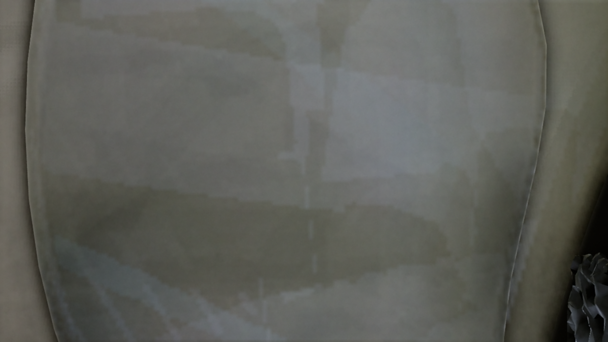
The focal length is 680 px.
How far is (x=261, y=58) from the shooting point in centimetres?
10.1

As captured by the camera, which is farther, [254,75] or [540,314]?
[540,314]

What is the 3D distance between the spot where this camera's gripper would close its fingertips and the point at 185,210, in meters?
0.02

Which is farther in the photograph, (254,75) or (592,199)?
(592,199)

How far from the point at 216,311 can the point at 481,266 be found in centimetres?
4.5

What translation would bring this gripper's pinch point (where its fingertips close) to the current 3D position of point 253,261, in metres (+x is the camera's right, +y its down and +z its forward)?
(-0.002, -0.007, 0.005)

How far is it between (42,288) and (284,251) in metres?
0.04

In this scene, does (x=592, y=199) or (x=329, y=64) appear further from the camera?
(x=592, y=199)

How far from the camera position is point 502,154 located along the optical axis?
4.36 inches

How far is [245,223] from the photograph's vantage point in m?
0.11

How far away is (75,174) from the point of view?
100 millimetres

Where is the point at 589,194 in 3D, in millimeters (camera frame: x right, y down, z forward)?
(53, 4, 126)

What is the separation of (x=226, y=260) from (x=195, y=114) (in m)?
0.02

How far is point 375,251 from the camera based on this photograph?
0.11 metres

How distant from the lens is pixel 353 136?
0.11m

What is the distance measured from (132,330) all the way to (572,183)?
81mm

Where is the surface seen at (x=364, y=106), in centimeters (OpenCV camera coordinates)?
(0.9, -1.0, 10.5)

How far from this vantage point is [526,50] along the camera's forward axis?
0.11 m

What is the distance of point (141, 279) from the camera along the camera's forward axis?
0.344ft

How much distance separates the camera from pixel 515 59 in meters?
0.11

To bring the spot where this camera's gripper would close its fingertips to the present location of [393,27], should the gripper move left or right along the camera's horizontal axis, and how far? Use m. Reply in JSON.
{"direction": "right", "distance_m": 0.019}

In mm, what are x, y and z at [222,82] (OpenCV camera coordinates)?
(-12, -13, 101)

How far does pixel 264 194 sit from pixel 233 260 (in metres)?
0.01

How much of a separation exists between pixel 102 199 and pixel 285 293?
3.2cm
